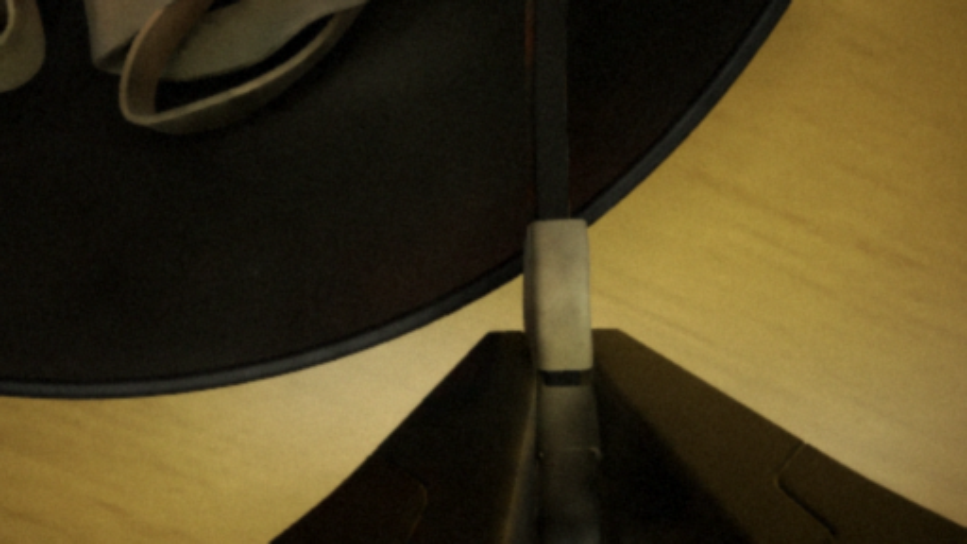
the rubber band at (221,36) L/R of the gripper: left
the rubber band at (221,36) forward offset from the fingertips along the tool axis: 2.4 inches
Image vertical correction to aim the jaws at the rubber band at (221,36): up
